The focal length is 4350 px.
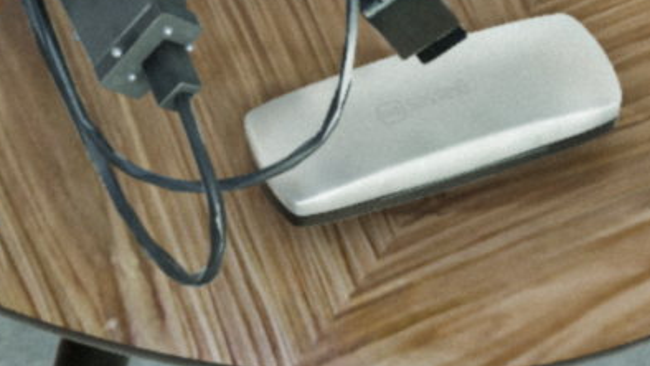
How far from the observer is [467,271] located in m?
1.808

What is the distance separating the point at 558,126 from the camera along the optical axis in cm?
182.2

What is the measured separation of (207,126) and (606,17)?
18.6cm

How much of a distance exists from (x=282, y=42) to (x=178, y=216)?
0.107 m

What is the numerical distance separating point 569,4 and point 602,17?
16mm

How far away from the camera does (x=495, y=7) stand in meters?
1.901

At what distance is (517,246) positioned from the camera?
181.8 cm

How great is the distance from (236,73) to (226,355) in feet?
0.497

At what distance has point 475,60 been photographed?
6.013ft

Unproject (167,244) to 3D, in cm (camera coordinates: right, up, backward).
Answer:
(-6.6, -2.6, -181.0)

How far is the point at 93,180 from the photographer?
1830 mm

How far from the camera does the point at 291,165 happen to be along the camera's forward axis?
1583 millimetres

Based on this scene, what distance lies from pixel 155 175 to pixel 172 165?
0.761ft

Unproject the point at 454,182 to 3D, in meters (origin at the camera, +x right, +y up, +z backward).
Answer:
(0.054, 0.000, -1.818)

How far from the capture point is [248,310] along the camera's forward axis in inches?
70.48

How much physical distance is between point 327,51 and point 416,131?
3.51 inches

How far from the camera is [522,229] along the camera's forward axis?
182.3 centimetres

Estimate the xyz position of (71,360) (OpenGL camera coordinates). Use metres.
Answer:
(-0.113, -0.079, -1.939)
